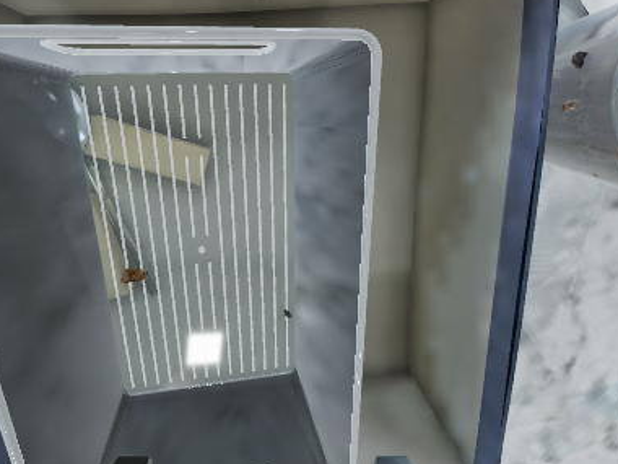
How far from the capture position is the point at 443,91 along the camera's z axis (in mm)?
235

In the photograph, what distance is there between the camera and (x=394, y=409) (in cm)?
29.7

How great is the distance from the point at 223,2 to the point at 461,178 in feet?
0.594

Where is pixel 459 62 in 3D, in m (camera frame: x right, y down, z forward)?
(0.087, -0.102, 0.215)

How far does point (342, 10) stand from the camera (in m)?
0.236

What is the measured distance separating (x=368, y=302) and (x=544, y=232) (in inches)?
6.29

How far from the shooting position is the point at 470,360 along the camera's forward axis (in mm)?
239

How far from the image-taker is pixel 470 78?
0.207 meters

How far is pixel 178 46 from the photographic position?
0.732 ft

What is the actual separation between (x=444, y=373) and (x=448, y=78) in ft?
0.661

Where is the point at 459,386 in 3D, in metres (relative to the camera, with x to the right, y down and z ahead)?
(0.097, 0.100, 0.254)

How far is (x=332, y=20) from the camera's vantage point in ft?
0.775

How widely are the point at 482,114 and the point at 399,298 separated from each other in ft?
0.540

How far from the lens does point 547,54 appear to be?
15.5 cm
